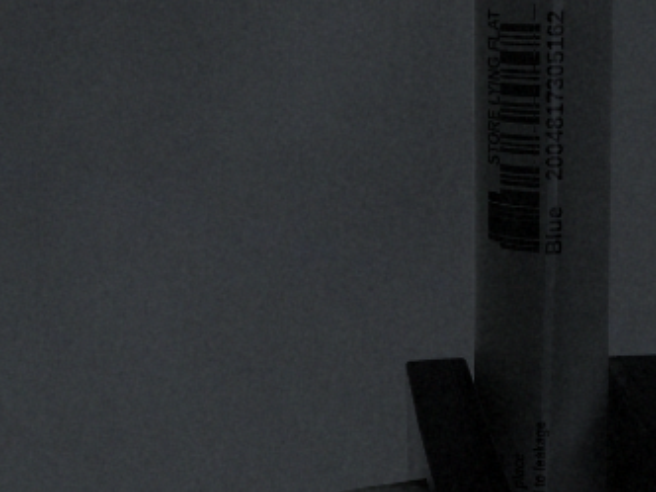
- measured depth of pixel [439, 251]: 30.2 cm
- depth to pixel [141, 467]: 31.4 cm
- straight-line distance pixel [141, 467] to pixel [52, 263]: 5.0 cm
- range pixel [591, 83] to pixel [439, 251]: 15.4 cm
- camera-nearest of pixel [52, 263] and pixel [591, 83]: Pixel [591, 83]
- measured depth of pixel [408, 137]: 29.4 cm
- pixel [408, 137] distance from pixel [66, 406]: 9.4 cm
